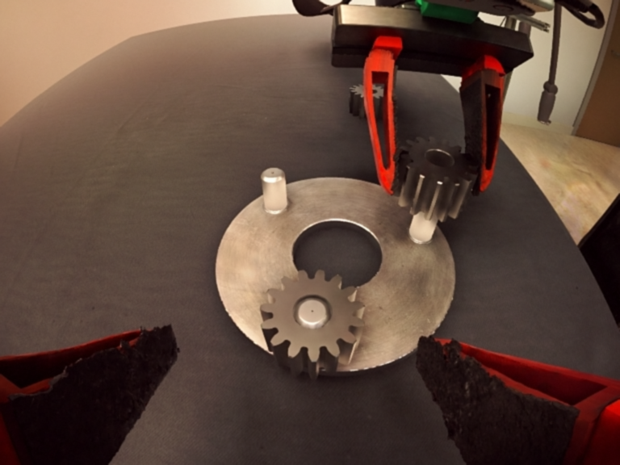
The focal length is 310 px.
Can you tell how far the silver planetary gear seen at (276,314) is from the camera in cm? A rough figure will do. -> It's about 12 cm away.
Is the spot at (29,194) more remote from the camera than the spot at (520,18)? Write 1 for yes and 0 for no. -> 0
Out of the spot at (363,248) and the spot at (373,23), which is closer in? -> The spot at (373,23) is in front.
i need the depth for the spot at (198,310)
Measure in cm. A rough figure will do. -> It's about 16 cm away.
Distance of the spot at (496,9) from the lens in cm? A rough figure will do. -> Maybe 9 cm.
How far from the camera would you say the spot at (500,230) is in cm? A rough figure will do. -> About 20 cm.
